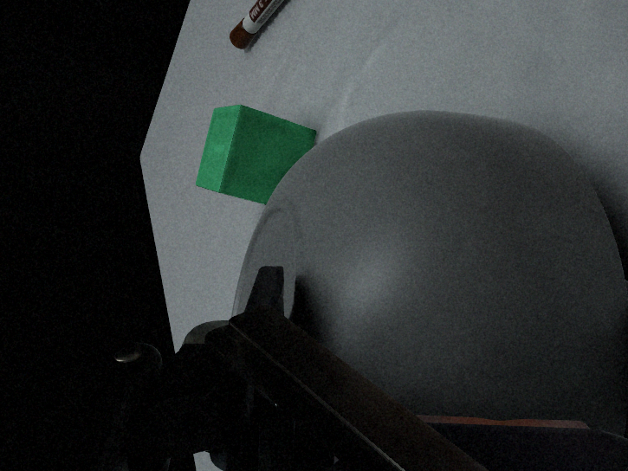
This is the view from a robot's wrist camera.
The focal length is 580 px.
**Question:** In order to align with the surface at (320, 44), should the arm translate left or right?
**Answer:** Left, as far as I can tell.

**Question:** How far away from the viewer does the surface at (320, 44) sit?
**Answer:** Approximately 39.6 cm.

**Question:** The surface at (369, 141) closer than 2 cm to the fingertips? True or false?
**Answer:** False.

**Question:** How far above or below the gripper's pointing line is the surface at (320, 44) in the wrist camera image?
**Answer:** Moving 5.4 cm up aligns it.

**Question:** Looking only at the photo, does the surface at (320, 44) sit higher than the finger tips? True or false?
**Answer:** True.

